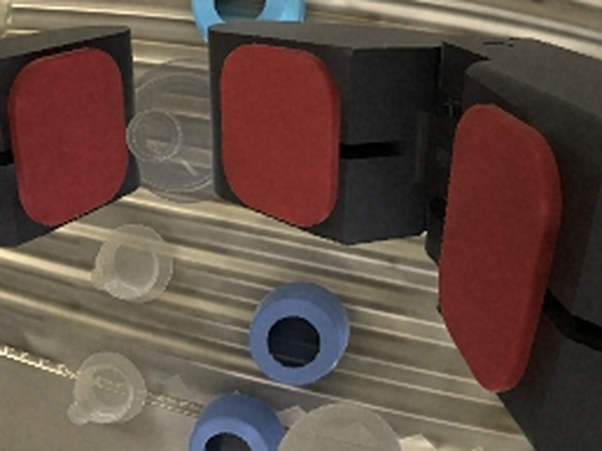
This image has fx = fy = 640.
<question>What distance is the blue collar ring at 220,440 from the camera at (centimetres)? Roughly is fine. Format: JSON</question>
<answer>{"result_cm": 28}</answer>
<question>Roughly how far is the blue collar ring at 220,440 from point 29,403 in the actual scene (centimetres)? Roughly is fine. Format: JSON</question>
<answer>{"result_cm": 12}</answer>
<question>Which one is more distant from the lens: point 430,115 or point 29,403? Format: JSON</question>
<answer>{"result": "point 29,403"}</answer>
<question>Point 73,368 vs point 278,125: is the first one nearer the camera? Format: JSON</question>
<answer>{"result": false}</answer>
<question>Would you say point 537,99 lies more than 4 centimeters from where the camera is? Format: JSON</question>
<answer>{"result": true}</answer>
